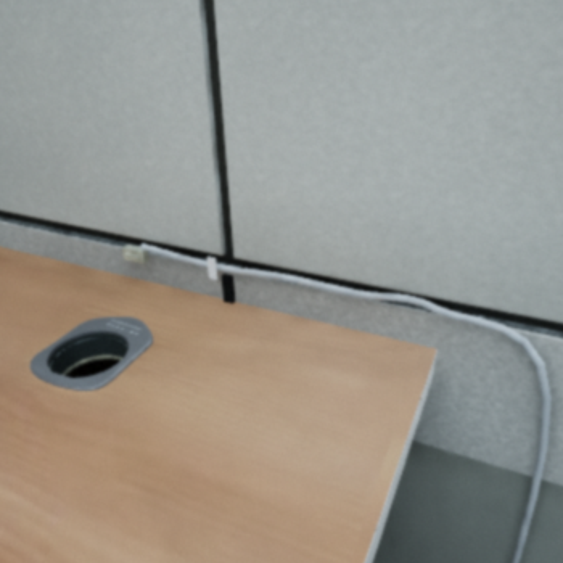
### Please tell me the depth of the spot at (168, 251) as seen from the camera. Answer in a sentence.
From the viewpoint of this photo, the spot at (168, 251) is 42.0 cm away.

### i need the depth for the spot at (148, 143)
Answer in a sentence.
The image puts the spot at (148, 143) at a depth of 38.8 cm.

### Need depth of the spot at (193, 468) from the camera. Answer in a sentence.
From the viewpoint of this photo, the spot at (193, 468) is 27.2 cm away.

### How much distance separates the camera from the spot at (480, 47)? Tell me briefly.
The spot at (480, 47) is at a depth of 26.6 cm.

